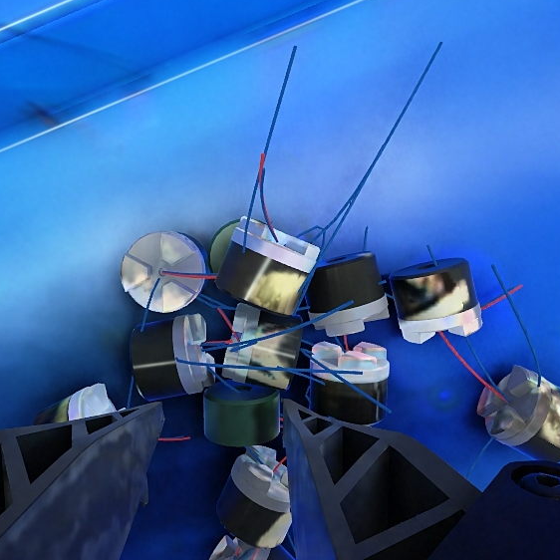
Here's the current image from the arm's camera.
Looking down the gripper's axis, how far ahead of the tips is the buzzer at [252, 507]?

8 millimetres

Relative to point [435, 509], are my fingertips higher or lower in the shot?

higher

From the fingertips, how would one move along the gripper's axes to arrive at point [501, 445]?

right 75 millimetres / down 14 millimetres / forward 26 millimetres

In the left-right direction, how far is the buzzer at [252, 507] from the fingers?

right 6 millimetres

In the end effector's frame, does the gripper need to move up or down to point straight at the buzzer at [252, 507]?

down

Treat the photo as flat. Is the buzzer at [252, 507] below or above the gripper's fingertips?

below

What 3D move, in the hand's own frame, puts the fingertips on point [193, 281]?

left 8 millimetres / up 34 millimetres / forward 13 millimetres

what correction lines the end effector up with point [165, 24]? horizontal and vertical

left 14 millimetres / up 94 millimetres

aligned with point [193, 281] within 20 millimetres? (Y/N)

N

